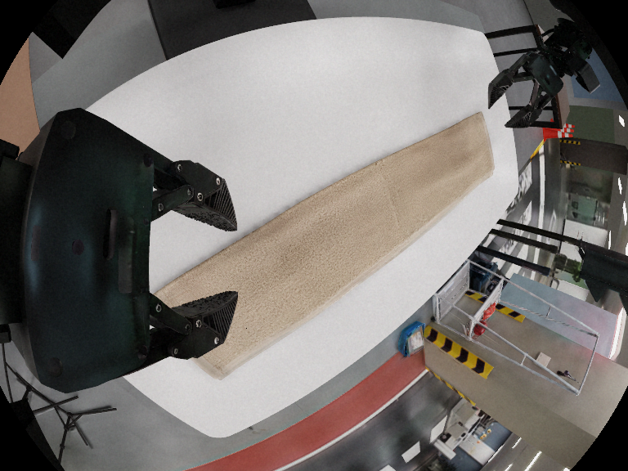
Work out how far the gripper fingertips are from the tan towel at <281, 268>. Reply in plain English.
11.6 centimetres.
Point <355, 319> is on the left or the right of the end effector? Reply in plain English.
Going by the photo, right.
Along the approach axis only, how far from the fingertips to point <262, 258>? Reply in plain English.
That'd be 9.6 centimetres.
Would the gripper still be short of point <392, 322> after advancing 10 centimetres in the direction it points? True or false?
True.
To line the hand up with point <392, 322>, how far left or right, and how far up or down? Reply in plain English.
Move the gripper 19.8 centimetres to the right and 12.7 centimetres down.
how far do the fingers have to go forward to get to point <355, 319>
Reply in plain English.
23.4 centimetres ahead.
